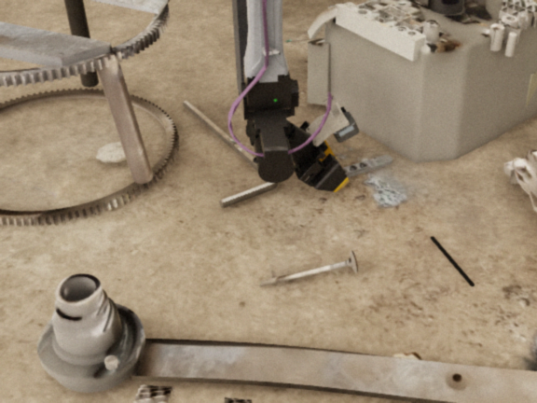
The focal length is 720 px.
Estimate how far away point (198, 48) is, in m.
1.651
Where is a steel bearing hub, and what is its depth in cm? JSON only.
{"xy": [107, 340], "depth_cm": 86.8}
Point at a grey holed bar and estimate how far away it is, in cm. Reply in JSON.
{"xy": [368, 165], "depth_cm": 129.9}
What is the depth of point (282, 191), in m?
1.237
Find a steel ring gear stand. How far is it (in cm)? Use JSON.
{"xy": [71, 56], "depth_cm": 101.2}
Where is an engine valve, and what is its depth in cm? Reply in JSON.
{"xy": [352, 258], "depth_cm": 106.8}
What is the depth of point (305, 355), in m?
0.937
